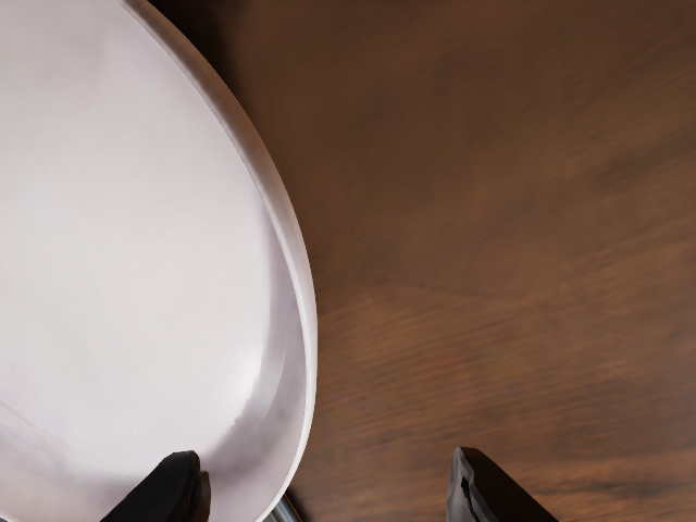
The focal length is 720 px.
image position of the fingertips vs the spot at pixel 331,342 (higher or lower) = Lower.
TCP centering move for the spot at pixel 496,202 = Right: 0.041m, then up: 0.005m.
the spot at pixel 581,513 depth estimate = 0.206m.
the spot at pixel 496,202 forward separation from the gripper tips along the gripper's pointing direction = 0.093m.
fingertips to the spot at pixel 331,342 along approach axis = 0.101m.
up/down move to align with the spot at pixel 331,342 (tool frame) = Down: 0.041m.
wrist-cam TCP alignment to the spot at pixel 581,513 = Right: 0.070m, then down: 0.085m.
